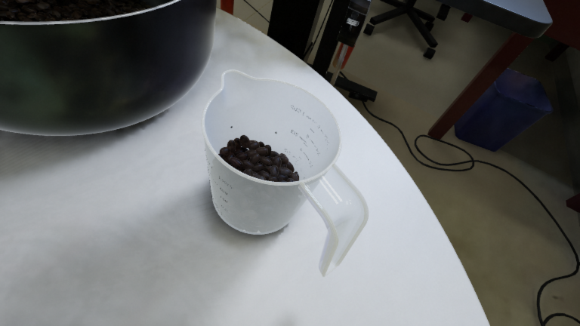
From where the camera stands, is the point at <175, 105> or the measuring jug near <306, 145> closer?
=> the measuring jug near <306, 145>
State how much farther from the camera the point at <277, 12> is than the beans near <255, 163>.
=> 25.5 cm
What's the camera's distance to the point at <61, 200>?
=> 21.1 cm
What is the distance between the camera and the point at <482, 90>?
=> 125.2 cm
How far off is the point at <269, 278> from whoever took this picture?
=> 21.1 cm
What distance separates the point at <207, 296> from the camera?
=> 19.6 cm
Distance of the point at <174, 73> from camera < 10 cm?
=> no
